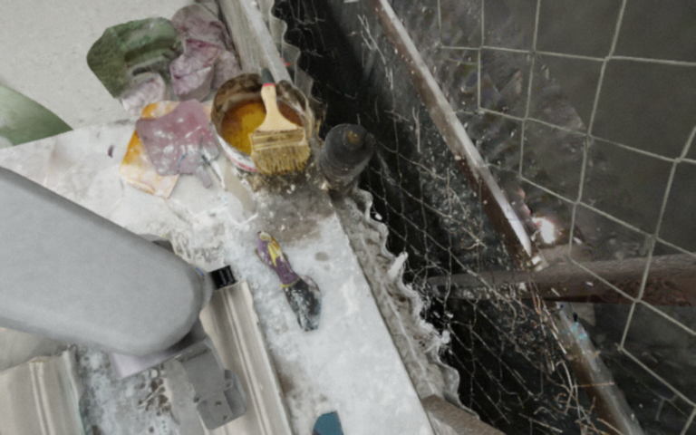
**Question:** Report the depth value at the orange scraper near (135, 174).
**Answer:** 51.9 cm

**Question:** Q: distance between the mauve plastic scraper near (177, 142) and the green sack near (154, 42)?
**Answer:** 85.4 cm

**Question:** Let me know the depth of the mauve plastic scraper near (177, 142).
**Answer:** 54.4 cm

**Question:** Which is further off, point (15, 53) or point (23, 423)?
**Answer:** point (15, 53)

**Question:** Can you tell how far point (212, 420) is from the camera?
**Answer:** 33.0 cm

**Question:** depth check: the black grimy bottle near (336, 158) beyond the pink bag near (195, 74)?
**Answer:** no

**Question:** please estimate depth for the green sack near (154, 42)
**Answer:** 112.7 cm

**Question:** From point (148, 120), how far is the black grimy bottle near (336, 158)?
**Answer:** 33.9 cm

